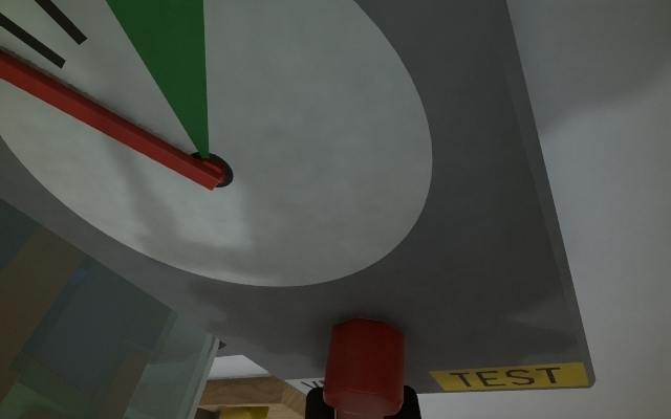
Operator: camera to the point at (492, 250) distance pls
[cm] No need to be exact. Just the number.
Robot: 7
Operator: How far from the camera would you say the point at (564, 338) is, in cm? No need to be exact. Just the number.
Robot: 9
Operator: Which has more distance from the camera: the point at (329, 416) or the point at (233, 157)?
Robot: point at (329, 416)
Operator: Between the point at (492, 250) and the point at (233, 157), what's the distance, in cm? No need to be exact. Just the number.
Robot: 5
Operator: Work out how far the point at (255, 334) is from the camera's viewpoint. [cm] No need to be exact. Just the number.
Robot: 11
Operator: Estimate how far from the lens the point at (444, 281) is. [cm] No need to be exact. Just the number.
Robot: 8
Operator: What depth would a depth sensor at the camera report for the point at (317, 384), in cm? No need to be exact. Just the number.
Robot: 14
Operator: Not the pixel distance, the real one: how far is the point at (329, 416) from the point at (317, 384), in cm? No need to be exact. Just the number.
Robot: 4
